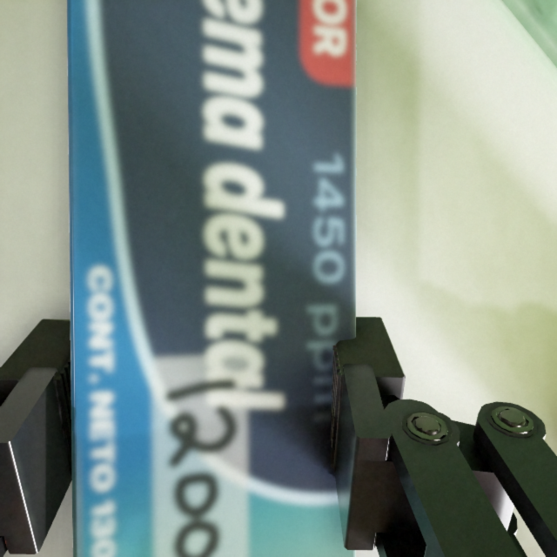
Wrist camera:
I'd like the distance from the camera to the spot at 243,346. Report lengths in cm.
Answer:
approx. 7.4 cm
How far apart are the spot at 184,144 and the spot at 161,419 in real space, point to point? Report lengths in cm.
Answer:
approx. 3.7 cm
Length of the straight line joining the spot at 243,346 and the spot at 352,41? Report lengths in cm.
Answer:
approx. 4.6 cm
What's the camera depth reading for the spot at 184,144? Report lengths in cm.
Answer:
approx. 7.1 cm
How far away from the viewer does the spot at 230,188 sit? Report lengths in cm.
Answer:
approx. 7.3 cm
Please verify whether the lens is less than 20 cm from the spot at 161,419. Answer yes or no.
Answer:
yes
